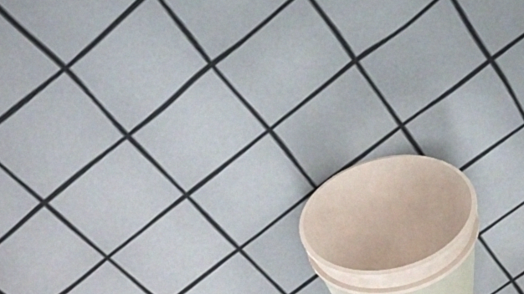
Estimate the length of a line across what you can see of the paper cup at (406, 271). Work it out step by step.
Real span ≈ 6.8 cm
Endpoints: (311, 265), (473, 276)
Apparent span = sqrt((473 - 311)^2 + (276 - 265)^2) = 162 px
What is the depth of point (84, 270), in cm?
33.4
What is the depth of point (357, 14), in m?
0.30
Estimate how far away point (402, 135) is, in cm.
32.7
